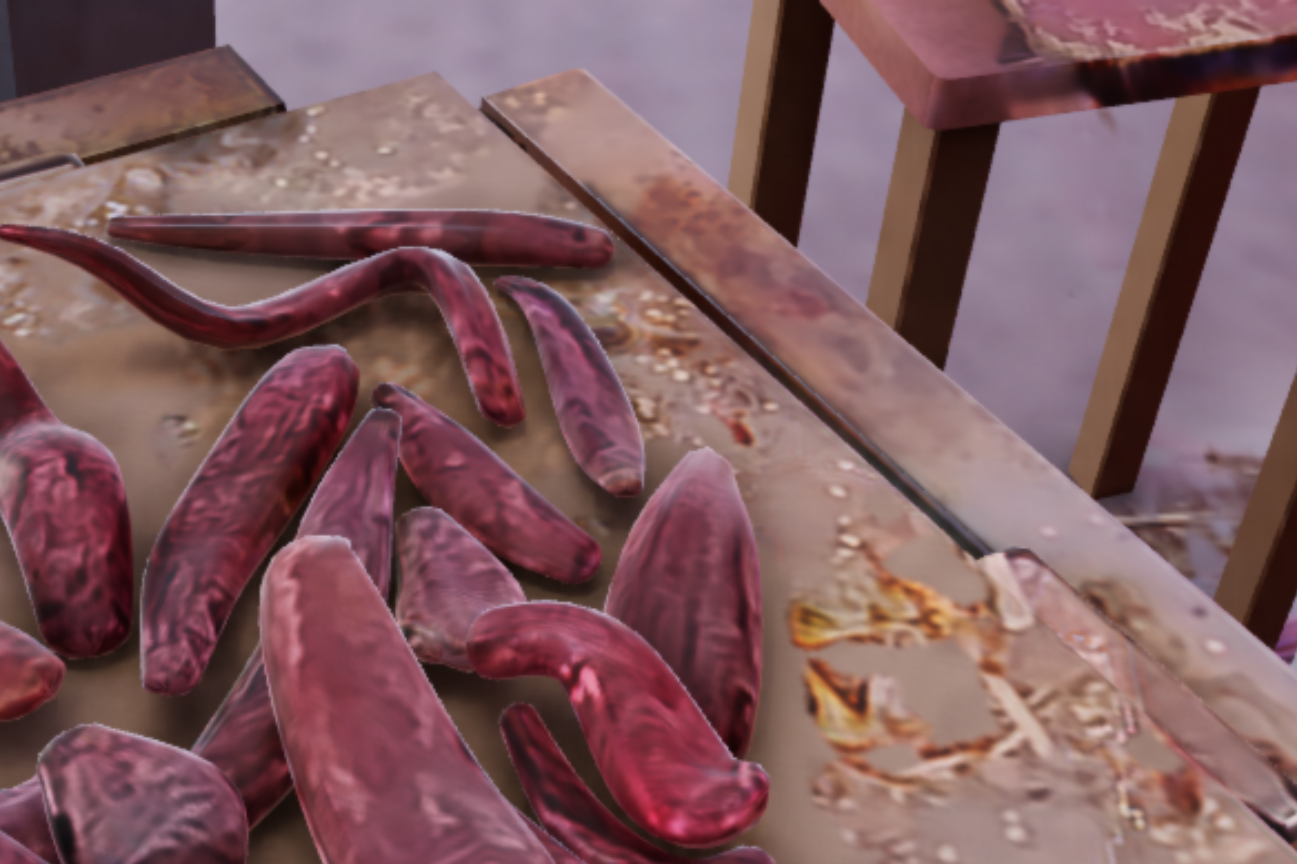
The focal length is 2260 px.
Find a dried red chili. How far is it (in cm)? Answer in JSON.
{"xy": [318, 396], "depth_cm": 52.7}
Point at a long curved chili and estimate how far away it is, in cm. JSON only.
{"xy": [323, 294], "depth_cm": 56.3}
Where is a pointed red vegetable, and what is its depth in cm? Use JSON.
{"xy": [69, 474], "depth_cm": 48.8}
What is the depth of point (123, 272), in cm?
53.8
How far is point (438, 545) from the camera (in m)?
0.501
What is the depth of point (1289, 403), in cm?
121.2
